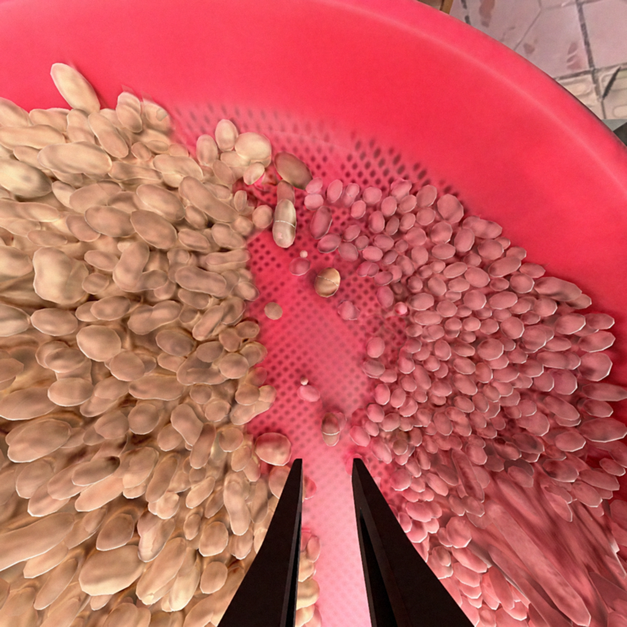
What's the camera depth reading for the spot at pixel 391,159? Reply in plain English. The z-distance from the camera to the spot at pixel 391,159 is 5.1 inches.
Distance from camera: which is greater, the spot at pixel 354,605 or the spot at pixel 387,507? Reply in plain English. Of the spot at pixel 354,605 and the spot at pixel 387,507, the one sitting further away is the spot at pixel 354,605.
In the actual world, the spot at pixel 391,159 is how far from the spot at pixel 387,507? Reply in plain English. The distance separating the spot at pixel 391,159 and the spot at pixel 387,507 is roughly 6.9 inches.
From where this photo was taken, how far away is the spot at pixel 170,557? Reply in plain English. Relative to the camera, the spot at pixel 170,557 sits at a depth of 3.8 inches.
